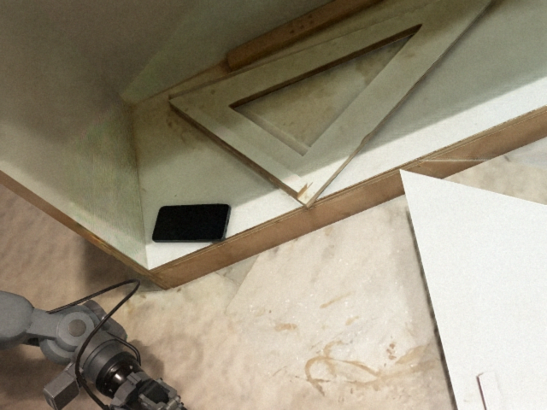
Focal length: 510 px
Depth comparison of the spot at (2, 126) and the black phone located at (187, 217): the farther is the black phone located at (187, 217).
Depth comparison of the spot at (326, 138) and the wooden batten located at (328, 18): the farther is the wooden batten located at (328, 18).
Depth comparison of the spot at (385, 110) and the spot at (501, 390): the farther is the spot at (385, 110).
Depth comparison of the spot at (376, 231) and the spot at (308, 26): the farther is the spot at (308, 26).
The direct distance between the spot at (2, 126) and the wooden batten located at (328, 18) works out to 71.9 centimetres.
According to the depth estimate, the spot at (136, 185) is 110.6 centimetres from the camera.
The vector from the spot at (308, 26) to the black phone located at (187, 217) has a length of 50.9 centimetres.
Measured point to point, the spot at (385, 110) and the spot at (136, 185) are 54.3 centimetres apart.
